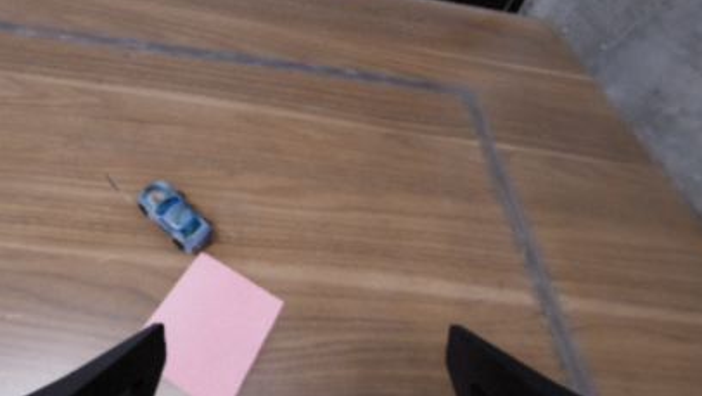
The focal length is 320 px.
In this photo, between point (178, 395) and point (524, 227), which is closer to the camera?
point (178, 395)

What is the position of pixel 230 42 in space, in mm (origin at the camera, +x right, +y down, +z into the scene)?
(-162, -208, 377)

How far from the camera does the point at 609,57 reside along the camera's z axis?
523mm

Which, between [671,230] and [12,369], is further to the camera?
[671,230]

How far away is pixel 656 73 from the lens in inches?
18.38

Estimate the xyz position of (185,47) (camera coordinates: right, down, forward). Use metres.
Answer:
(-0.210, -0.191, 0.351)

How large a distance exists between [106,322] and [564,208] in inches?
16.82

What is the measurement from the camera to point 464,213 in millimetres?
342

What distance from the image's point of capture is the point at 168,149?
28.0 centimetres

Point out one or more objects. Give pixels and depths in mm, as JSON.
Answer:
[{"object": "pink sticky note", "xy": [213, 344], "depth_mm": 223}]

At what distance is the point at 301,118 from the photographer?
34.5cm

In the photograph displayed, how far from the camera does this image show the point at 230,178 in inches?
11.23

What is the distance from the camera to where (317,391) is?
23.2cm

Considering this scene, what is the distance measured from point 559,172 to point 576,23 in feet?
1.128

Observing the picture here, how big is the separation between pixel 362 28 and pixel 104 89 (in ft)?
1.174

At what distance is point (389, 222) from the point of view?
31.2 centimetres

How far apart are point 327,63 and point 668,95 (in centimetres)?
42.3

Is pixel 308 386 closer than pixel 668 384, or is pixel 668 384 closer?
pixel 308 386
